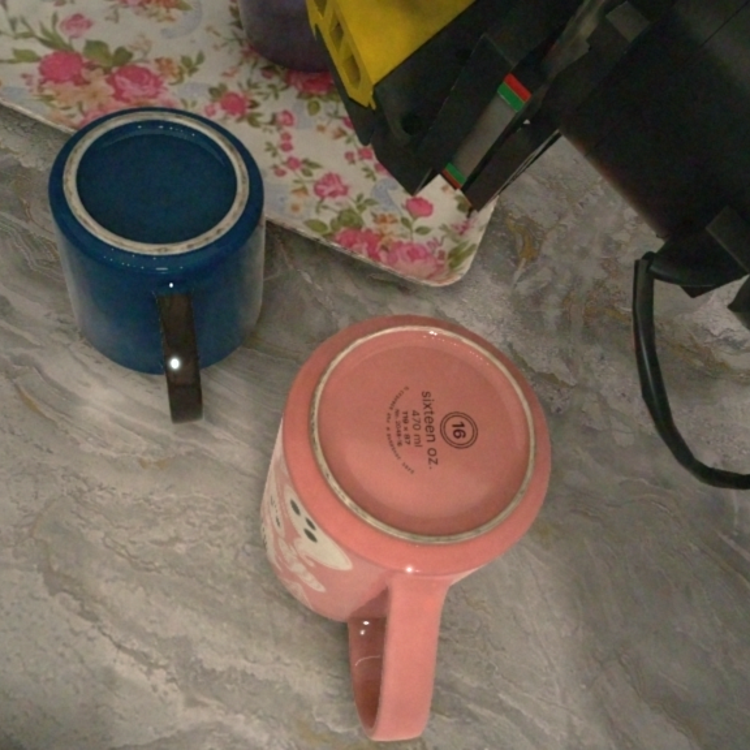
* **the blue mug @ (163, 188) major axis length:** 0.114 metres
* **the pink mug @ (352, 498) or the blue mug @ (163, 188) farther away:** the blue mug
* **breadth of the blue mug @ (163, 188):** 0.080 metres
